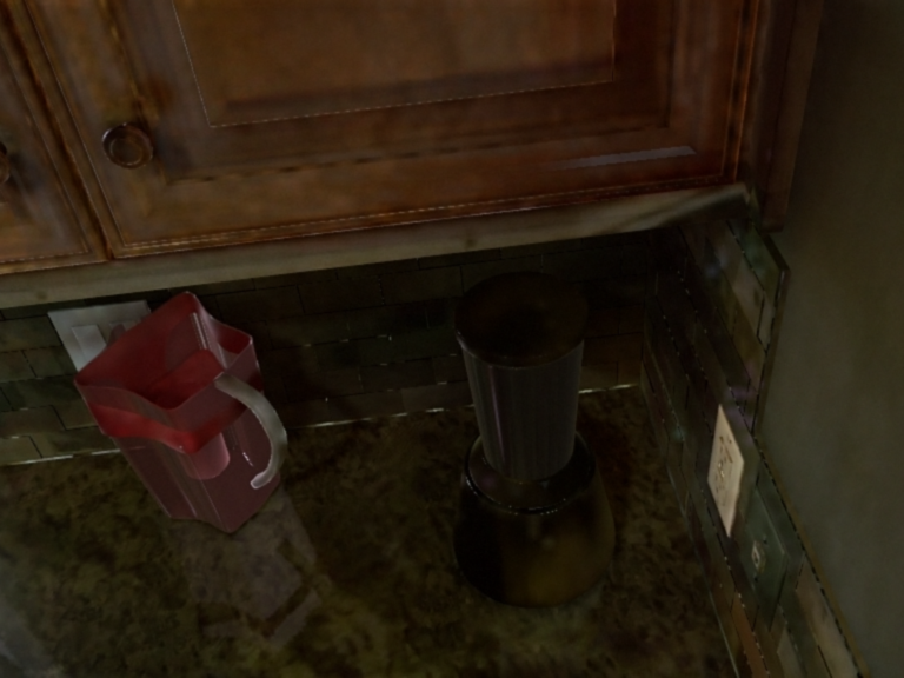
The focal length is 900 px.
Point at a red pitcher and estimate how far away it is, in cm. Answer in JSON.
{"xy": [187, 411], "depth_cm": 95.3}
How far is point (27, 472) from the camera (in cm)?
121.6
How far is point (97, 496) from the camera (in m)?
1.18
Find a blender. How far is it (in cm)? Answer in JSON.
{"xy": [527, 384], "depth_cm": 82.8}
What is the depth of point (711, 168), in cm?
66.6
